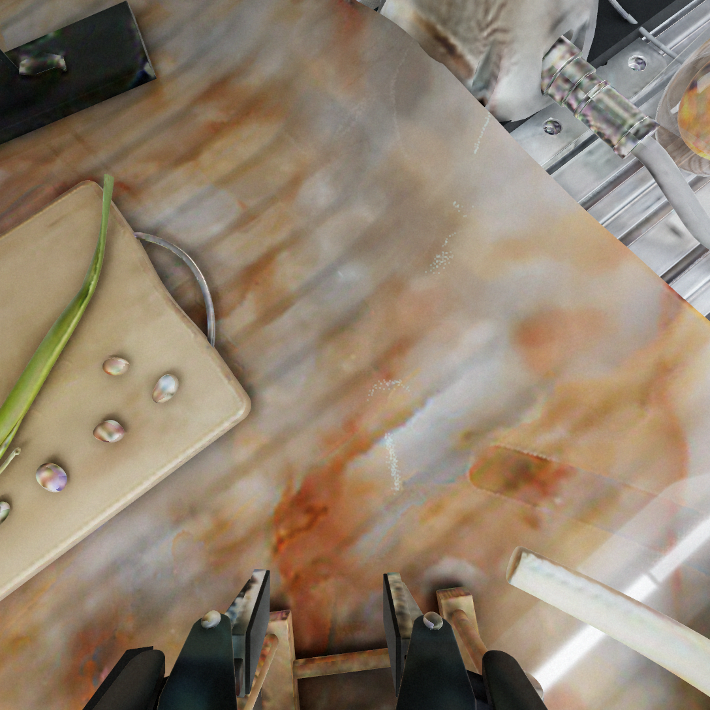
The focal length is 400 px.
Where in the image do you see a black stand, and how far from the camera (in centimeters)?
(96, 45), 34.3 centimeters

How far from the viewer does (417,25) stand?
269 mm

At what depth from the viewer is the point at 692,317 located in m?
0.282

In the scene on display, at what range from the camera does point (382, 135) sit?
306mm

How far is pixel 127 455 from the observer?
26.6 centimetres

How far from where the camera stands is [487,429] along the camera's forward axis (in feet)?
0.931

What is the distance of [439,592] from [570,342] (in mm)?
188

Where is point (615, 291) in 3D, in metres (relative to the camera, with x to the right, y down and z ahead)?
(0.180, -0.044, 0.289)

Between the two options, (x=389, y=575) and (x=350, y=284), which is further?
(x=350, y=284)

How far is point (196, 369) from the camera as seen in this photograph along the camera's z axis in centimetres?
27.8

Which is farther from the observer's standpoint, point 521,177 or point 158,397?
point 521,177

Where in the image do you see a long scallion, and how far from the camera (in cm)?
(584, 590), 17.4 cm

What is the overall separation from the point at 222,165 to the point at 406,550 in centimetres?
32.7

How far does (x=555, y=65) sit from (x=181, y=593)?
0.427 m

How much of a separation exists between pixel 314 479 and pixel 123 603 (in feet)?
0.486

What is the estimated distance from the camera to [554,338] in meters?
0.293

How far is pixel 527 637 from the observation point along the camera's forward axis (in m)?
0.257

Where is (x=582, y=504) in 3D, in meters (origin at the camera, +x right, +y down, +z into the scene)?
(0.148, 0.098, 0.273)

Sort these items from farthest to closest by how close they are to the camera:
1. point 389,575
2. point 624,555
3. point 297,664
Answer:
point 624,555 → point 297,664 → point 389,575
